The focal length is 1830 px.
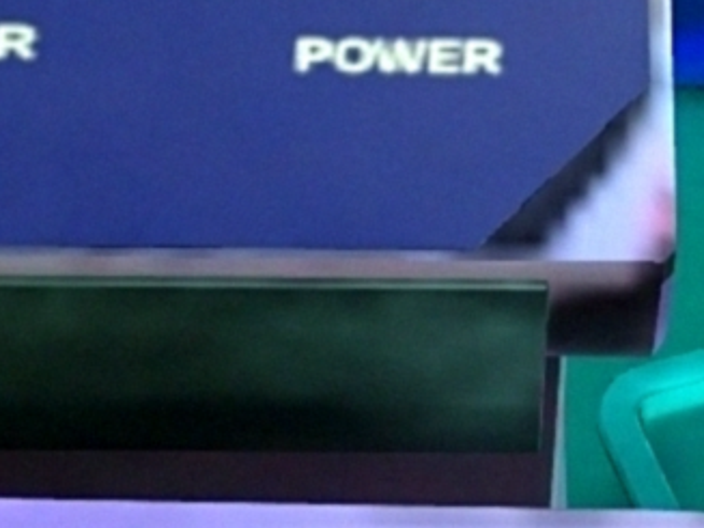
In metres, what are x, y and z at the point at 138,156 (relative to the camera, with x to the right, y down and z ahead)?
(-0.020, -0.010, 0.177)

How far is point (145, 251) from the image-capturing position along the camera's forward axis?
0.576ft

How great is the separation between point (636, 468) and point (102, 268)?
24.9 cm

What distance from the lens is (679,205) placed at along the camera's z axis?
0.541 m

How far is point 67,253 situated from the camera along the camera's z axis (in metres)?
0.176

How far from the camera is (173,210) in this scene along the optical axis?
0.175m

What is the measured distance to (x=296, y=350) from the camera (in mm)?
182

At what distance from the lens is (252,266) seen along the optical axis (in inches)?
6.91

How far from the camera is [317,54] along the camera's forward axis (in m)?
0.179

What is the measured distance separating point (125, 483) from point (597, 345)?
0.079 m

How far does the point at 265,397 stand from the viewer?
0.188 metres

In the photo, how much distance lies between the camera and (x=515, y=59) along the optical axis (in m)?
0.177

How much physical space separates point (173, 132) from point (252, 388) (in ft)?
0.092

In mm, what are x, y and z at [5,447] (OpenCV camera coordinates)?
(-36, 19, 197)

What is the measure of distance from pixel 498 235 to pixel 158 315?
34 millimetres

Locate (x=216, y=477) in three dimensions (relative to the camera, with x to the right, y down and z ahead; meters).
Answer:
(-0.017, 0.027, 0.235)
